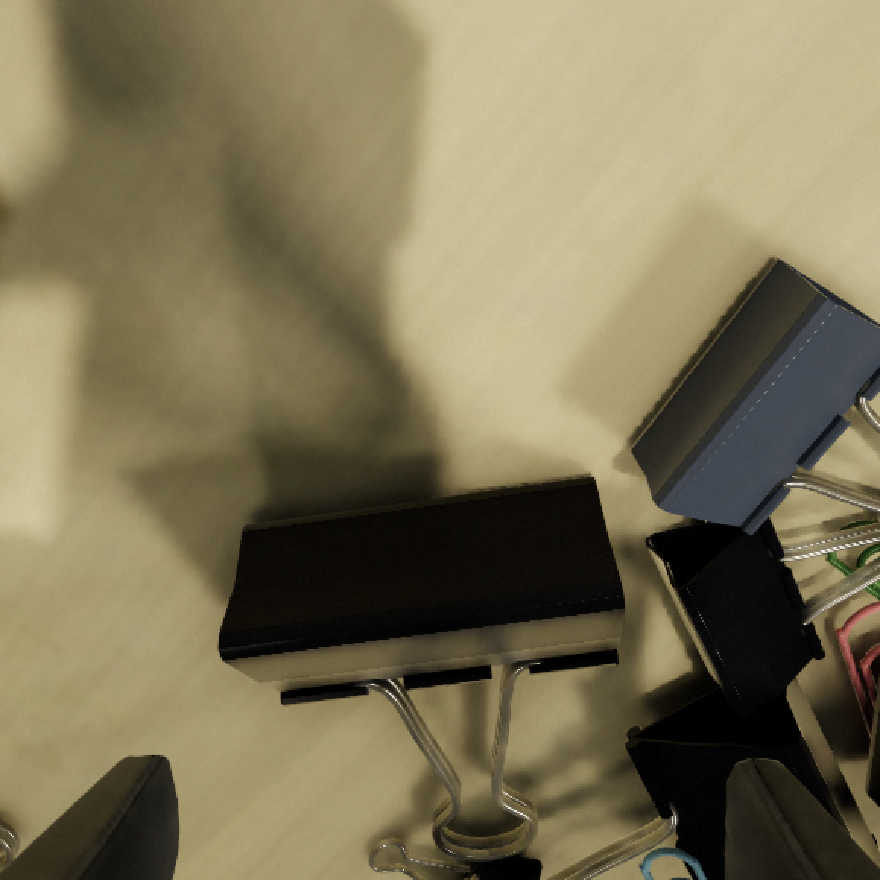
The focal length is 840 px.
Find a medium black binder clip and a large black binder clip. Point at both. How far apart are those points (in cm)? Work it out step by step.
Medium black binder clip: at (765, 625), depth ~ 12.0 cm
Large black binder clip: at (517, 608), depth ~ 10.3 cm
Difference in the image plane ~ 3.8 cm
Depth difference = 12.0 - 10.3 = 1.7 cm
Straight-line distance = sqrt(difference in the image plane**2 + depth difference**2) = sqrt(3.8**2 + 1.7**2) = 4.2 cm
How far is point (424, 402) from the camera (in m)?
0.115
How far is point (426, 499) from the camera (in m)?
0.122
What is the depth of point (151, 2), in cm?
9.3
